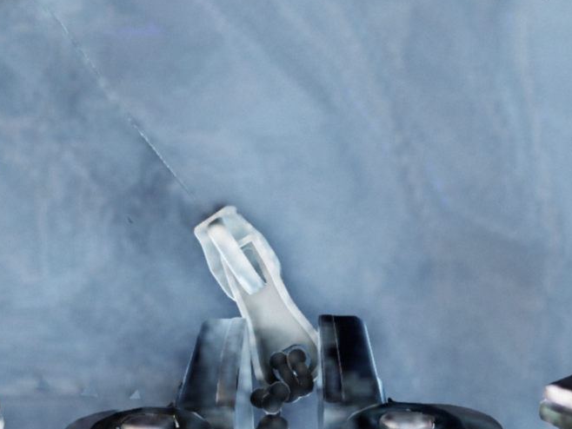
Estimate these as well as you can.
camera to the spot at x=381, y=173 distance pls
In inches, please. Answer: approximately 5.4 in
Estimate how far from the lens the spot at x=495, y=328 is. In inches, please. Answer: approximately 5.3 in
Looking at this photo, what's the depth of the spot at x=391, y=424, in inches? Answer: approximately 3.1 in
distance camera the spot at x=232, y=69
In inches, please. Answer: approximately 5.3 in
